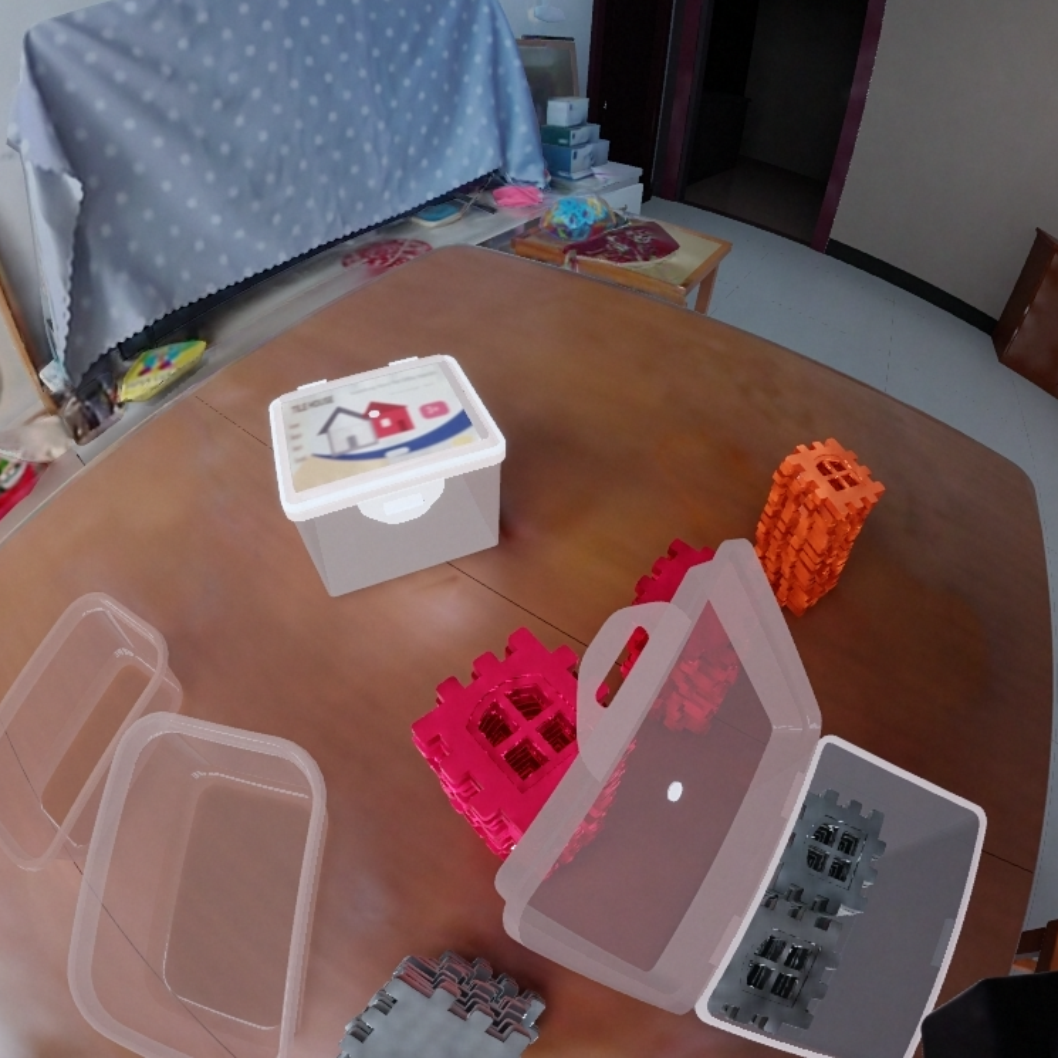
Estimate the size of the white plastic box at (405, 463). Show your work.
Physical span: about 12.2 cm
Endpoints: (281, 503), (501, 433)
Apparent span = sqrt((501 - 281)^2 + (503 - 433)^2) = 231 px
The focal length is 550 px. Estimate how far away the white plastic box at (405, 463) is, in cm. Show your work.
Distance from the camera = focal length * physical span / apparent span = 550 * 12.2 / 231 = 29.0 cm
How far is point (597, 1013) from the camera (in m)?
0.18
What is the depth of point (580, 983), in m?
0.19
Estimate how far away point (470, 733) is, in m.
0.15
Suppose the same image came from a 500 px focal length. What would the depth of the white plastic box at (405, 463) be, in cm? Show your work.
Distance from the camera = focal length * physical span / apparent span = 500 * 12.2 / 231 = 26.4 cm
